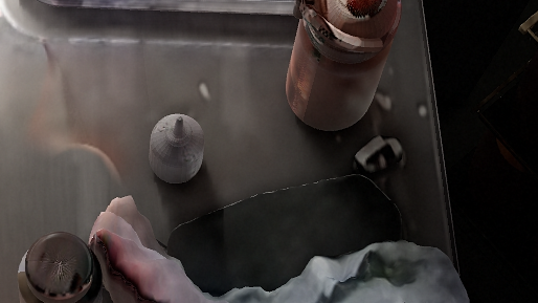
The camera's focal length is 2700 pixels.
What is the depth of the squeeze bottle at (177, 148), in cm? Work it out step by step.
Physical size ≈ 3.8 cm
Opposite edges: (149, 146), (204, 150)
Apparent size = √((204 - 149)² + (150 - 146)²) = 55 px
Depth = focal length · physical size / apparent size = 2700 · 3.8 / 55 = 186.5 cm
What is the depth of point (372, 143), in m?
1.928
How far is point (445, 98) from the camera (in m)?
2.717
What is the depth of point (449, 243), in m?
1.916
